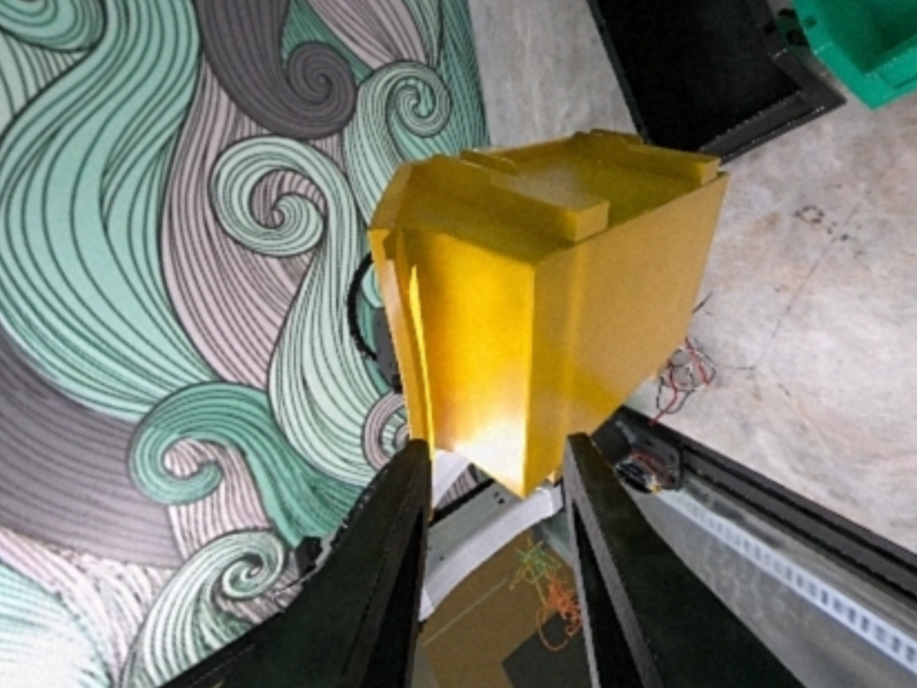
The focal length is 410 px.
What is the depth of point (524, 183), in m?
0.139
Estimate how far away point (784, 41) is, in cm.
25.1
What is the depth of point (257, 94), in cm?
55.0
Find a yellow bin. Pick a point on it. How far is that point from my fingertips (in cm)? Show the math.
Where the fingertips would meet: pixel (495, 454), depth ~ 10.1 cm
Yellow bin: pixel (533, 319), depth ~ 11.6 cm
Forward = object depth - fingertip depth = 11.6 - 10.1 = 1.5 cm
Right of the fingertips ~ 1.0 cm
Down from the fingertips ~ -3.1 cm
Straight-line distance = sqrt(forward**2 + right**2 + down**2) = sqrt(1.5**2 + 1.0**2 + (-3.1)**2) = 3.6 cm
